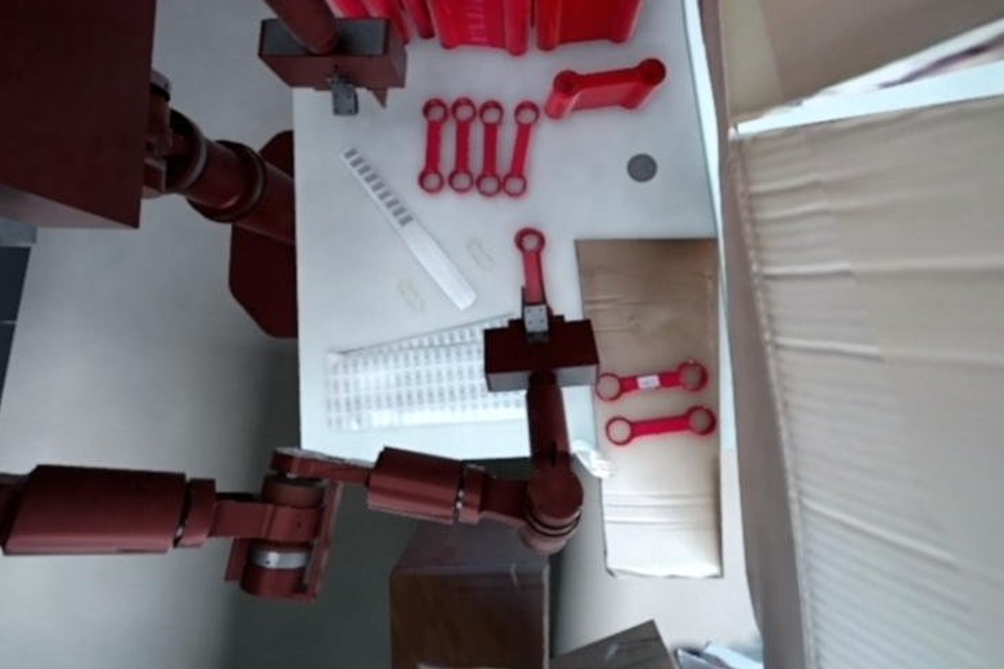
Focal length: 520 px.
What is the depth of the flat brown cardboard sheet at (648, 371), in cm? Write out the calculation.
Real size ≈ 47.5 cm
Edges: (646, 238), (652, 577)
Size in the image = √((652 - 646)² + (577 - 238)²) = 339 px
Distance from the camera = focal length × real size / size in the image = 520 × 47.5 / 339 = 72.9 cm
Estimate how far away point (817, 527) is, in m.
0.27
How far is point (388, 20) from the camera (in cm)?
53.2
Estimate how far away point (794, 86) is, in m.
0.27
